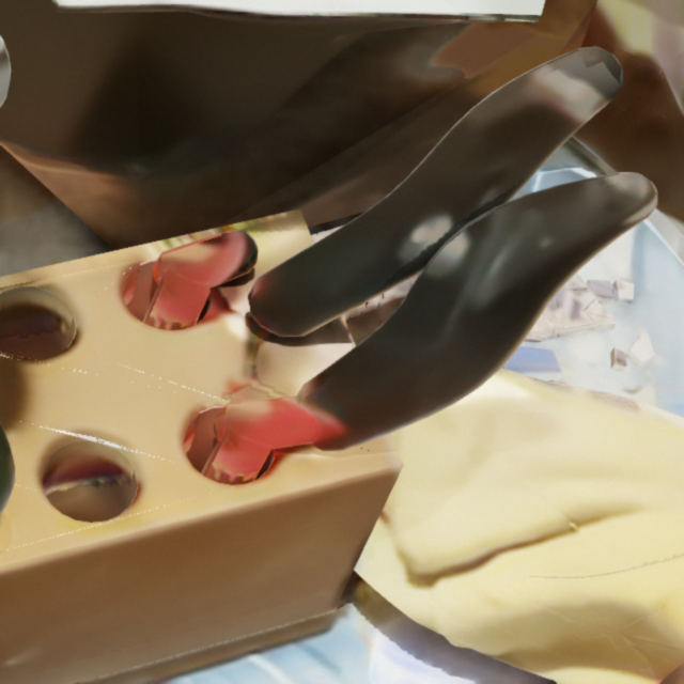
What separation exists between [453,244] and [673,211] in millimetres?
199

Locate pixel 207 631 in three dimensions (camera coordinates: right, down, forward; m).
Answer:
(-0.034, 0.073, 0.457)

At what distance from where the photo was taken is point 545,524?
467mm

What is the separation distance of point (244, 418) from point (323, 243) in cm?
4.4

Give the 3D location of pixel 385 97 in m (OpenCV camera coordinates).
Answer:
(0.011, -0.062, 0.457)

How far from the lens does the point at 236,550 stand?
1.390ft

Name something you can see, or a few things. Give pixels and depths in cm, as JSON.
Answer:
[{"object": "tile fragment", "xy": [637, 353], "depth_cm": 55.0}, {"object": "nippers", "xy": [466, 277], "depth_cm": 39.7}, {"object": "tile chips", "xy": [579, 289], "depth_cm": 56.1}]

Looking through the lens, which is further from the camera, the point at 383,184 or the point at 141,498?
the point at 383,184

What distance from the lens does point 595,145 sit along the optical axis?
58.2 cm

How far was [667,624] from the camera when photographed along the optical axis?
45.2 cm

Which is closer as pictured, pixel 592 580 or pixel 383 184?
pixel 592 580

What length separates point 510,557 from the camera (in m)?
0.463

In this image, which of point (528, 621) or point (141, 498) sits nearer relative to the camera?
point (141, 498)

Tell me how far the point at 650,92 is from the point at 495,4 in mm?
194

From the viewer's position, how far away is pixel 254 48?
430 millimetres

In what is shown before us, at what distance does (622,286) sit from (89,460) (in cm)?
21.5

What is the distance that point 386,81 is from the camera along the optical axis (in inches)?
17.74

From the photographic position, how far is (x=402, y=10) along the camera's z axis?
0.384 m
